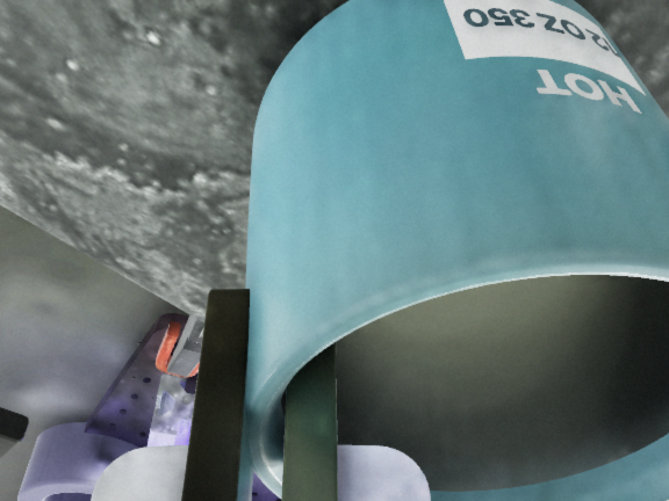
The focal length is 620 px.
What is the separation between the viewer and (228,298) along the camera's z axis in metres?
0.10

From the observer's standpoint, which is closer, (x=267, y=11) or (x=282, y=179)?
(x=282, y=179)

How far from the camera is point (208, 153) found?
0.533ft

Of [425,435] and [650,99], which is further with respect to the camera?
[425,435]

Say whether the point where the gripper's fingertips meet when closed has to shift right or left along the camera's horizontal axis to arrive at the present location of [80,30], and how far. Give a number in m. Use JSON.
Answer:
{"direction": "left", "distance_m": 0.046}

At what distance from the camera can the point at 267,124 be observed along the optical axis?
122 millimetres

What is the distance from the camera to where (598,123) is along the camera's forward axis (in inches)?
3.37

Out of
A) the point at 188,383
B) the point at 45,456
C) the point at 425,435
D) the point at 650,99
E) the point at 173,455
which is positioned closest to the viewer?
the point at 173,455

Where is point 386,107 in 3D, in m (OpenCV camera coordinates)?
(0.008, -0.021, 0.093)

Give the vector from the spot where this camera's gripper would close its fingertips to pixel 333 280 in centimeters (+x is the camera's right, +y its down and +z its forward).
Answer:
(1.1, -1.0, -3.2)

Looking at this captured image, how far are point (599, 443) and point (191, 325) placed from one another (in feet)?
0.89

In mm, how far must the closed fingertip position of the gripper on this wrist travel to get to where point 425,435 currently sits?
47

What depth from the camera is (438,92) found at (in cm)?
9.1

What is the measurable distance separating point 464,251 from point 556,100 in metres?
0.03

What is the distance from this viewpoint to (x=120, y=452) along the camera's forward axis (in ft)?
1.62

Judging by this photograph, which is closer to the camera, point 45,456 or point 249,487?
point 249,487

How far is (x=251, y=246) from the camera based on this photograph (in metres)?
0.11

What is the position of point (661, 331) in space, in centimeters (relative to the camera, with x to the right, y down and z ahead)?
(6.0, 1.5, 11.8)

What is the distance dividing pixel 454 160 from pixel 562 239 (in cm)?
1.8

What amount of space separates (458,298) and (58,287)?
30.7 cm

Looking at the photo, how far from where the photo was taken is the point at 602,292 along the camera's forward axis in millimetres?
135

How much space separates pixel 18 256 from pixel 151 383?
13.2 cm

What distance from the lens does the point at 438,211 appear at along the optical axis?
7.6cm

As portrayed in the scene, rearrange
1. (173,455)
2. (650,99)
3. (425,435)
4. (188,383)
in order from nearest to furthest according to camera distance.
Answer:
(173,455)
(650,99)
(425,435)
(188,383)

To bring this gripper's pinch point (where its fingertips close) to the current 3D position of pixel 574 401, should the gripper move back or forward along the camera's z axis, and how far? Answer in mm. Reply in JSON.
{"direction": "forward", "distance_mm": 20}

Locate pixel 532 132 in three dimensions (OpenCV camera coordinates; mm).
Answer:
(26, -15, 82)

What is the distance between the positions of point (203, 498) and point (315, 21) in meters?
0.10
